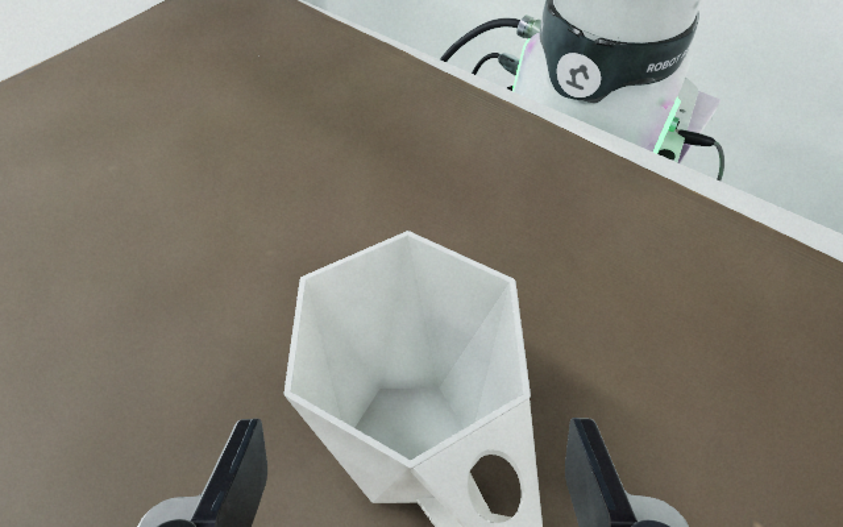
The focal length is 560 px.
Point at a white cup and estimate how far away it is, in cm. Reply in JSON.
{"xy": [382, 395], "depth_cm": 28.0}
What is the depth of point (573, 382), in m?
0.290
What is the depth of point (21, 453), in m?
0.266
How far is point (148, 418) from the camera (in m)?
0.277
